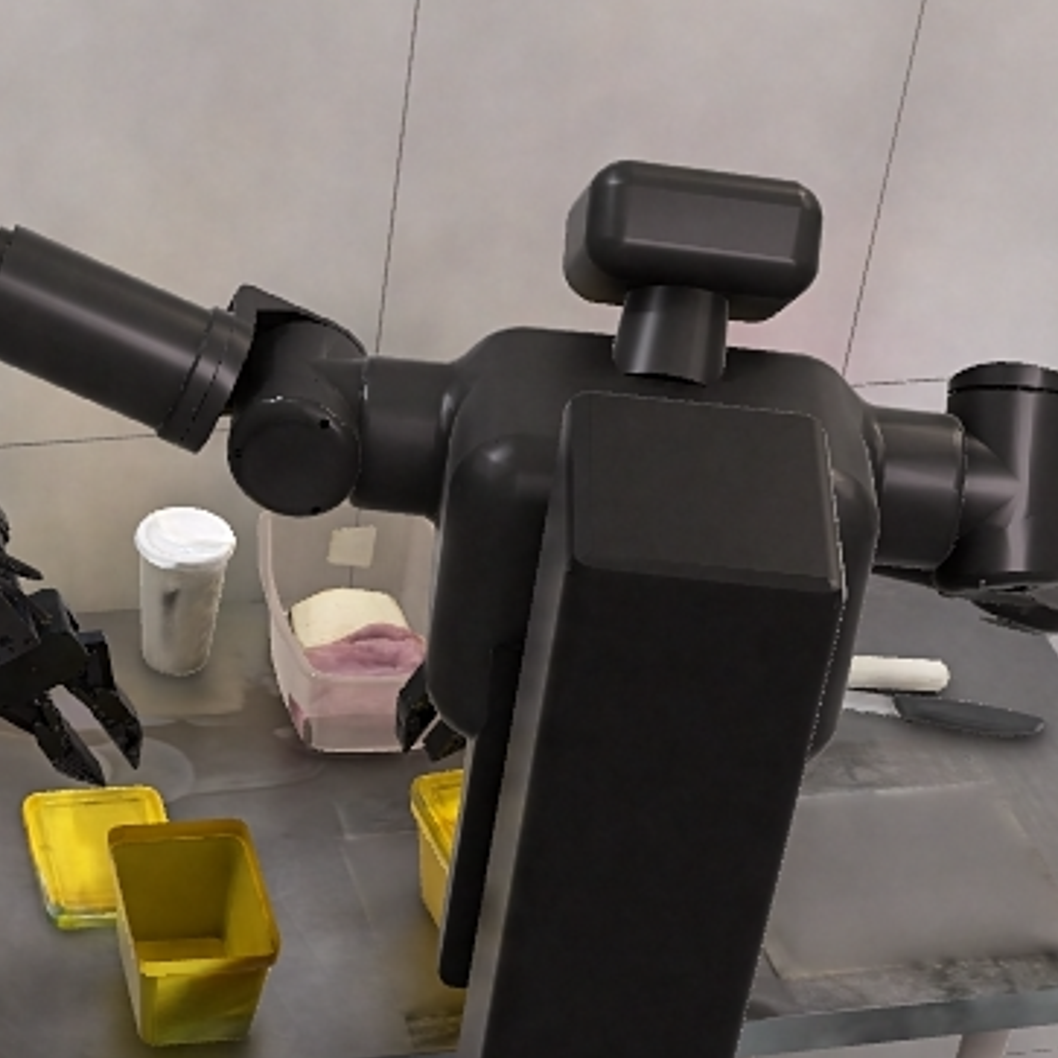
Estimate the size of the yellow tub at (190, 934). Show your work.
Physical size ~ 17.2 cm
Opposite edges: (185, 822), (212, 1040)
Size in pixels = sqrt((212 - 185)**2 + (1040 - 822)**2) = 220 px
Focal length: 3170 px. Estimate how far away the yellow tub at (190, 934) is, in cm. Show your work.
Distance = focal length * physical size / size in pixels = 3170 * 17.2 / 220 = 247.8 cm
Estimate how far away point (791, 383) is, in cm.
197.8
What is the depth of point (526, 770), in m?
1.80
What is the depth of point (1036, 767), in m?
2.74
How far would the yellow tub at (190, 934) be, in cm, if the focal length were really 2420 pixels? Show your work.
Distance = focal length * physical size / size in pixels = 2420 * 17.2 / 220 = 189.2 cm
